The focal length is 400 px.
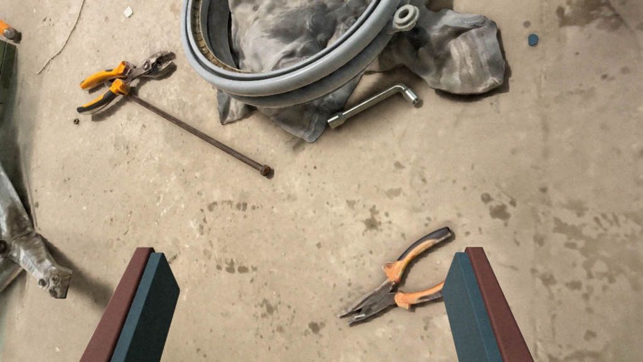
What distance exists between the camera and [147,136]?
2.234ft

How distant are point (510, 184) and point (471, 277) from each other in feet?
1.261

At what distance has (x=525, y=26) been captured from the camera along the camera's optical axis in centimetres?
45.7

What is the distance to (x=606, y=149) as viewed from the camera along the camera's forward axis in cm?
41.2

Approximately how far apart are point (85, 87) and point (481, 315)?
0.823m

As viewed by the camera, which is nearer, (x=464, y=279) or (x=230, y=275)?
(x=464, y=279)

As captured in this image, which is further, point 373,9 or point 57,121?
point 57,121

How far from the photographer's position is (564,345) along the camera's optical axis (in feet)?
1.336

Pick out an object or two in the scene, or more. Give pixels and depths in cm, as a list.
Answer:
- orange needle nose pliers (374, 297): 48.3 cm
- chrome socket wrench (331, 119): 52.5 cm
- yellow black pliers (91, 108): 70.5 cm
- large grey ring (367, 31): 42.7 cm
- long rusty rod (260, 168): 56.5 cm

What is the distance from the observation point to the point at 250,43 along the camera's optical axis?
22.78 inches

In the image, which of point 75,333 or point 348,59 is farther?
point 75,333

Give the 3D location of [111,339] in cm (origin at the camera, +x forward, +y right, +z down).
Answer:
(8.9, -4.6, 3.5)

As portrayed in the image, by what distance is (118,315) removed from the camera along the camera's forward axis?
93mm

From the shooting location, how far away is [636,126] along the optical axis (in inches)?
15.91

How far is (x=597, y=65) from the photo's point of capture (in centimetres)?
42.4

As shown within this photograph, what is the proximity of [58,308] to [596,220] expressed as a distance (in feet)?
2.747

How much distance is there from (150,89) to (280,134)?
0.916 ft

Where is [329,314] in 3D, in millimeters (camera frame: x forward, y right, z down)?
(513, 10, 170)
